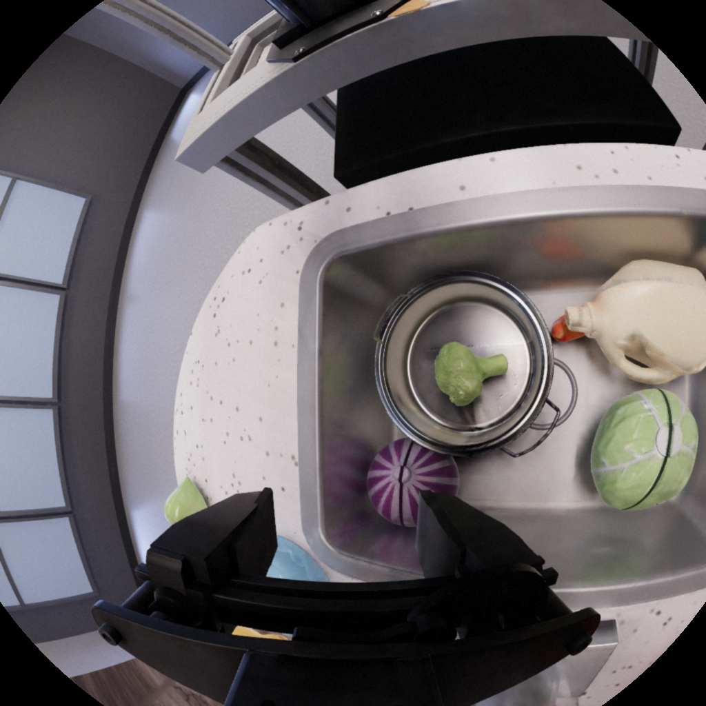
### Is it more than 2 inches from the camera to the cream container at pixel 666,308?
yes

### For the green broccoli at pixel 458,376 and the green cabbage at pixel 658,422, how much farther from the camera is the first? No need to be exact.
approximately 3 inches

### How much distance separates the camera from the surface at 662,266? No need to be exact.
approximately 3 inches

